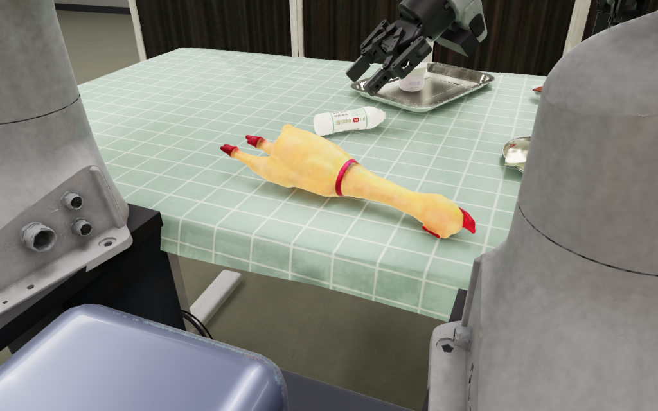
> From the camera's viewpoint, is the spot at (330,27) closer in than the white bottle seen at (333,121)? Return JSON.
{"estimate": false}
> For this image, determine the depth of the orange rubber chicken seen at (306,159). (Unit: cm) Return JSON.
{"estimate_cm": 55}
> I'd like the distance from the camera to the spot at (75,146). (Unit: cm) Return JSON.
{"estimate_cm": 45}
> How far does the camera sit from the spot at (126,393) in cm? Return JSON.
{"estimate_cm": 31}
